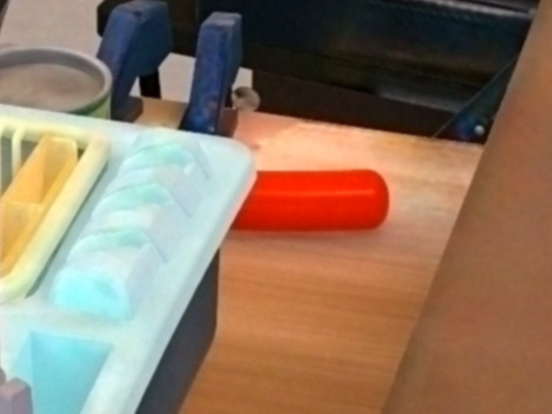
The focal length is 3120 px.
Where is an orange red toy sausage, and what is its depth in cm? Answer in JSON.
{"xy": [310, 209], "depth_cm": 133.9}
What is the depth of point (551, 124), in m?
1.25
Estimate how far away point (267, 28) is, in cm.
171.2
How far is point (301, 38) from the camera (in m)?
1.71
